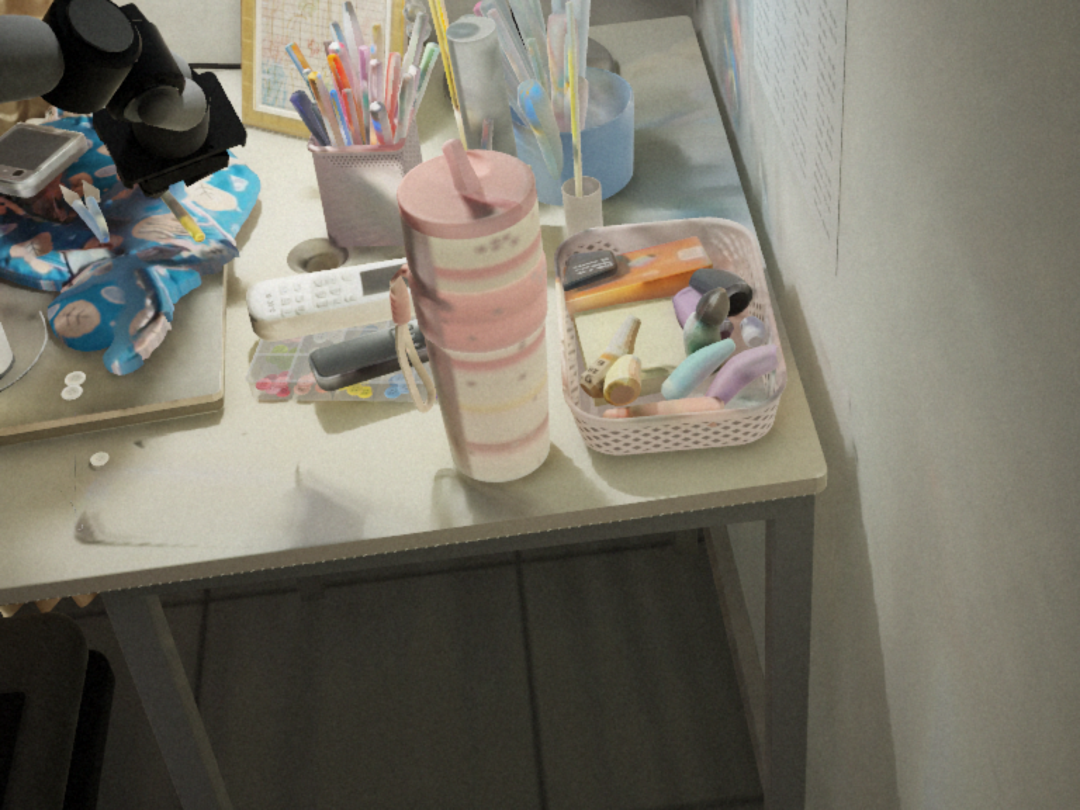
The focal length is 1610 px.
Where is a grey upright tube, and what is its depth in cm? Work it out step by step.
Position in the image: (481, 44)
Endpoints: (457, 93), (506, 85)
Apparent size = √((506 − 457)² + (93 − 85)²) = 50 px
Actual size ≈ 3.8 cm
Depth = focal length × actual size ÷ apparent size = 1610 × 3.8 ÷ 50 = 122.4 cm
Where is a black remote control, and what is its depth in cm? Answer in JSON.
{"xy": [378, 345], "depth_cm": 118.9}
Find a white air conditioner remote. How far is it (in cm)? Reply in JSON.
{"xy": [291, 297], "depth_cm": 122.7}
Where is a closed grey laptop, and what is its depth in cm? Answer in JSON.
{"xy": [148, 394], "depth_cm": 119.3}
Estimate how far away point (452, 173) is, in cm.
98.7
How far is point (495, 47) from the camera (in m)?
1.205
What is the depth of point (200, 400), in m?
1.188
